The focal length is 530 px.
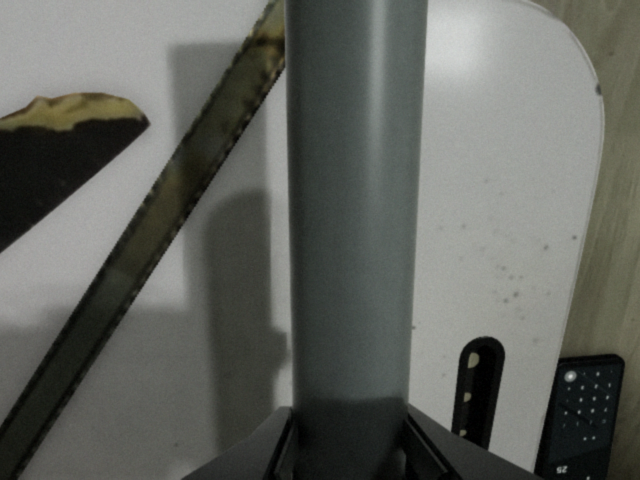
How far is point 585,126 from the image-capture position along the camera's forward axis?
0.765 feet

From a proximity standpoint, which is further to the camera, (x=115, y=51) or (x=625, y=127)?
(x=625, y=127)

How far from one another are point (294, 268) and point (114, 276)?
0.392ft

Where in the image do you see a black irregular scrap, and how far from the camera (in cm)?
[19, 148], 20.3 cm

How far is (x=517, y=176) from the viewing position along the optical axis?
235mm

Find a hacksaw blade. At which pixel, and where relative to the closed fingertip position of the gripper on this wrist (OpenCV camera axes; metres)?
(32, 411), offset (-0.135, 0.016, 0.068)

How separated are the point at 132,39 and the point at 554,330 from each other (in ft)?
0.755

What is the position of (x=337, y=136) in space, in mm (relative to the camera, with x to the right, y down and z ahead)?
(4, -23, 115)

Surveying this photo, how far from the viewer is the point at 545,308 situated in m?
0.255

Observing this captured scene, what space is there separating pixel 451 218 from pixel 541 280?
0.057m

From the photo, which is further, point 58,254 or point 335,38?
point 58,254

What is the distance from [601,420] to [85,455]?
552mm

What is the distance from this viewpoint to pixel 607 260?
1.788ft

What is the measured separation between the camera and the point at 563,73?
0.225 m

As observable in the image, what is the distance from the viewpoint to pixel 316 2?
11.0cm

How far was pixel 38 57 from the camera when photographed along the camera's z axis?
197 mm

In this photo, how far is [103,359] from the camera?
232 mm

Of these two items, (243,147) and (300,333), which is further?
(243,147)

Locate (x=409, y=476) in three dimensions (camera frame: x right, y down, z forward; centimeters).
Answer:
(2.5, 6.7, 15.0)
